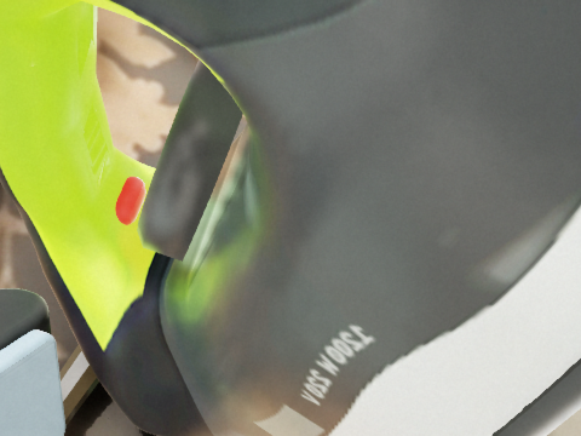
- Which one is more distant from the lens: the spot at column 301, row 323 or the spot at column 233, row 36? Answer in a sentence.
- Of the spot at column 301, row 323 and the spot at column 233, row 36, the one with the larger depth is the spot at column 301, row 323.
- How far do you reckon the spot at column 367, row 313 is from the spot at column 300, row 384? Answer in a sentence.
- The distance separating the spot at column 367, row 313 and the spot at column 300, row 384 is roughly 3 centimeters.
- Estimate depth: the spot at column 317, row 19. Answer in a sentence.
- From the lens, the spot at column 317, row 19 is about 9 centimeters away.
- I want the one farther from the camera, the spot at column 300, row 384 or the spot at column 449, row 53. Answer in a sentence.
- Between the spot at column 449, row 53 and the spot at column 300, row 384, the one that lies farther from the camera is the spot at column 300, row 384.
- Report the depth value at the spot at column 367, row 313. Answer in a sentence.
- The spot at column 367, row 313 appears at a camera distance of 11 centimeters.
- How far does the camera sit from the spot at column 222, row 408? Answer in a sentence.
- The camera depth at the spot at column 222, row 408 is 19 centimeters.
